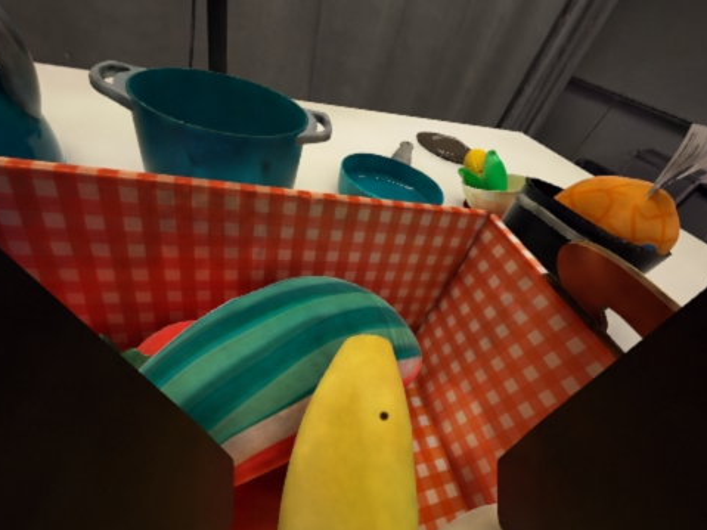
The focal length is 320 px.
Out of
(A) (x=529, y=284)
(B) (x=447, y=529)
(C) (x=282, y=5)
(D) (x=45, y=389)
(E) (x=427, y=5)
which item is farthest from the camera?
(E) (x=427, y=5)

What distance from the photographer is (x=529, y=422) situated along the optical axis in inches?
5.04

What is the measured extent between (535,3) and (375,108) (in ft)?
2.460

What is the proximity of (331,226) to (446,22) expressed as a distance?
1307 millimetres

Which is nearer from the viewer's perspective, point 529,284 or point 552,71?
point 529,284

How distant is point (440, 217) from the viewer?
6.02 inches

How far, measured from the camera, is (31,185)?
0.324 ft

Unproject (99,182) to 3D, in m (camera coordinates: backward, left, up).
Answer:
(-0.104, 0.080, 0.026)

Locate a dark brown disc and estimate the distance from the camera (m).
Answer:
[450,152], 0.514 m

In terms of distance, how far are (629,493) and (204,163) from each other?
8.63 inches

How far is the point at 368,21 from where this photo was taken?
98.1cm

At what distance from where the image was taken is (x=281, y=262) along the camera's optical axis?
13.9 centimetres

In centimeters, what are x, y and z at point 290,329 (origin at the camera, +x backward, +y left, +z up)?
(-8.5, 1.7, -1.7)

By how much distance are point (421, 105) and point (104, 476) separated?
1481mm

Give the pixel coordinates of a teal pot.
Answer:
[245,118]

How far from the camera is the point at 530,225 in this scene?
242 millimetres

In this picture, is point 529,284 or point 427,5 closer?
point 529,284

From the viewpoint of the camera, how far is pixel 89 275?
0.117m

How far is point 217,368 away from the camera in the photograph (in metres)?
0.075
